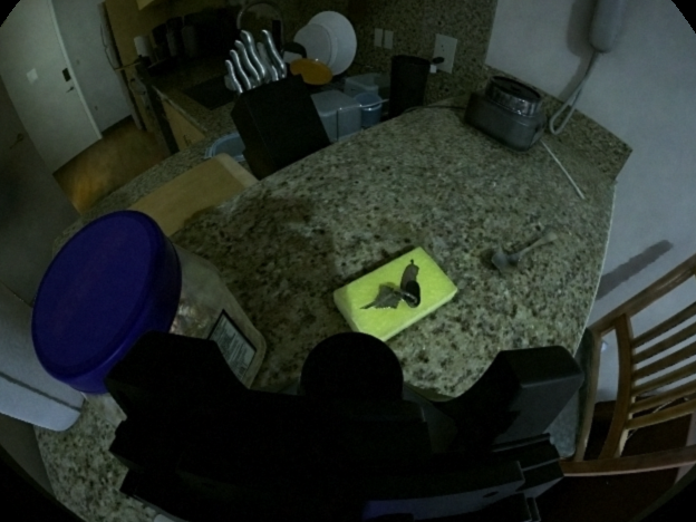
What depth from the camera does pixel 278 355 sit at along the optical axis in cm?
26.8

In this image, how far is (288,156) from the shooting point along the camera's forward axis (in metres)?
0.49

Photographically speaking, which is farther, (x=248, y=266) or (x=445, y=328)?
(x=248, y=266)

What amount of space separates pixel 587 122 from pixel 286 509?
0.83 meters

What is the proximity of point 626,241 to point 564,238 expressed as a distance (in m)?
0.48

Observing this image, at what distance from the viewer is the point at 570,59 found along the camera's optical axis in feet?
1.36

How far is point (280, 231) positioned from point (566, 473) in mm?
860

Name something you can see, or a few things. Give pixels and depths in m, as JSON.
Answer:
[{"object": "keys", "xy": [412, 291], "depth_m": 0.284}, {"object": "yellow sponge", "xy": [438, 293], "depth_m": 0.288}, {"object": "knife", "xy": [281, 74], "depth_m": 0.443}, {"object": "wooden chair", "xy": [568, 446], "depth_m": 0.444}]

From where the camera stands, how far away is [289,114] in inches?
18.54

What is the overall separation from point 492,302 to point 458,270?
57mm

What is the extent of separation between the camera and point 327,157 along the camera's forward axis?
0.46 metres

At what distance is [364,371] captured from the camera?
105 mm

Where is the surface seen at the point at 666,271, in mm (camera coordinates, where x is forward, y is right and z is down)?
(449, 905, 33)

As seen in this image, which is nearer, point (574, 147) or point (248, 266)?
point (248, 266)

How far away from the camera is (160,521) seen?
14.8 cm

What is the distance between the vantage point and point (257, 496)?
0.03 meters

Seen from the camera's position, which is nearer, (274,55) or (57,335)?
(57,335)

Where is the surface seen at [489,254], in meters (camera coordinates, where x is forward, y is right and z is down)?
(0.344, 0.184, -0.008)
